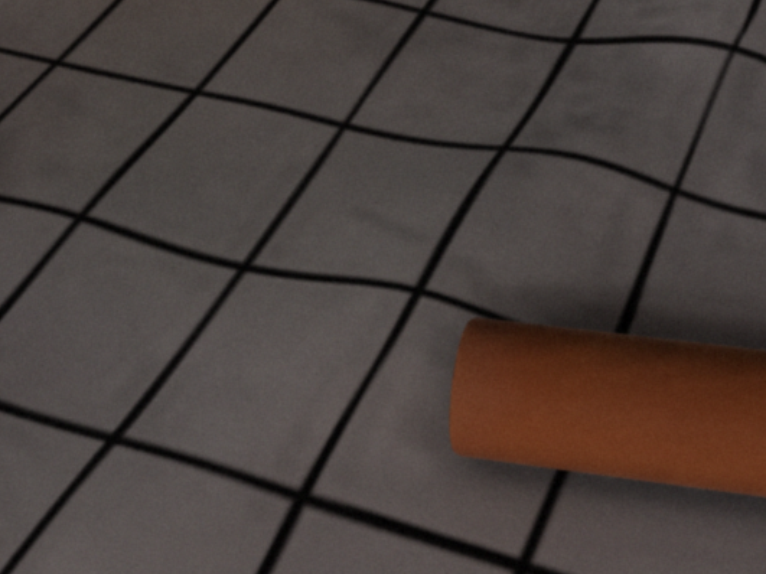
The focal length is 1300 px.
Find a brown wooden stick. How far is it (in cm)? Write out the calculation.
Pixel: (595, 417)
Endpoints: (714, 490), (731, 346)
Apparent span = √((731 − 714)² + (490 − 346)²) = 145 px
Physical span ≈ 2.3 cm
Depth = focal length × physical span ÷ apparent span = 1300 × 2.3 ÷ 145 = 20.6 cm
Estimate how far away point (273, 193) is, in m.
0.277
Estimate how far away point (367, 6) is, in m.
0.324
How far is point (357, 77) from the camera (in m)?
0.303
